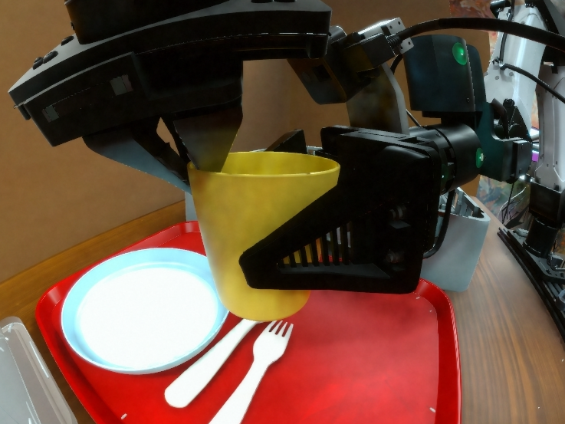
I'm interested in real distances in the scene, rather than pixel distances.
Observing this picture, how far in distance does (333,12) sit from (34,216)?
3.766ft

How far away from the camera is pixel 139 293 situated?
0.235 m

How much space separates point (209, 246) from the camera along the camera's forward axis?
0.112 metres

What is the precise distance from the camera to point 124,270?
10.43 inches

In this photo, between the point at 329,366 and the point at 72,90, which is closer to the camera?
the point at 72,90

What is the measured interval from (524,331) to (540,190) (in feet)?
0.780

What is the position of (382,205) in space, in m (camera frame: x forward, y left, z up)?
(0.093, -0.040, 0.003)

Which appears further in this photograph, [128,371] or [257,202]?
[128,371]

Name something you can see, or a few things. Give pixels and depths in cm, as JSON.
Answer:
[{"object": "white utensil", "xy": [264, 356], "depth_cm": 17.3}, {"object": "light blue plate", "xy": [134, 296], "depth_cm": 22.9}, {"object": "white spoon", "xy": [203, 376], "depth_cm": 15.0}]

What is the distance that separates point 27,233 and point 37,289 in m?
0.102

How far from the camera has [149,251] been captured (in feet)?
0.940

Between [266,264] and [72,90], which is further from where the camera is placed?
[266,264]

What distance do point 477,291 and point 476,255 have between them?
0.207 feet

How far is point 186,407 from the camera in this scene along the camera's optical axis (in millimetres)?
128

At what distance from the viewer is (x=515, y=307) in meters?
0.214

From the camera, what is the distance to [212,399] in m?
0.139

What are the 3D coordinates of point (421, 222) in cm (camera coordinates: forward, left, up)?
(8.8, -5.5, -0.4)

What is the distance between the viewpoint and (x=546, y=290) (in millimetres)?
206
